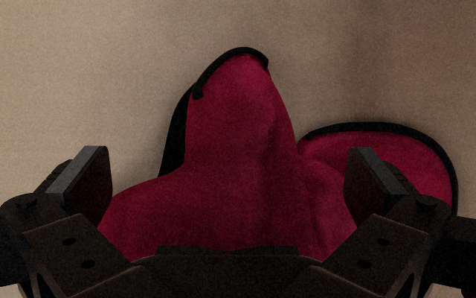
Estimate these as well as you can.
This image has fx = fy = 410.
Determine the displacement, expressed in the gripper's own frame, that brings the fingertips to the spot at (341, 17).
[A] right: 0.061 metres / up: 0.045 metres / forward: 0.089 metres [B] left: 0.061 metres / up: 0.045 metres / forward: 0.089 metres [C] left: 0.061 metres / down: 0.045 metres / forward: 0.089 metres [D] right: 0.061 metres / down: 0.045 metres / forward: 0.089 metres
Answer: A
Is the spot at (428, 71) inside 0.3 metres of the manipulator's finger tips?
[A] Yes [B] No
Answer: A
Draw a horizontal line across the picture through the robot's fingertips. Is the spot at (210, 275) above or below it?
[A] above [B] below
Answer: B
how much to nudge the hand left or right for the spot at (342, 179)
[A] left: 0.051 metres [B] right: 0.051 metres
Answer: B
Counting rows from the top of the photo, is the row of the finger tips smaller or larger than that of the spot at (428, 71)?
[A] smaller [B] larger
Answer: B
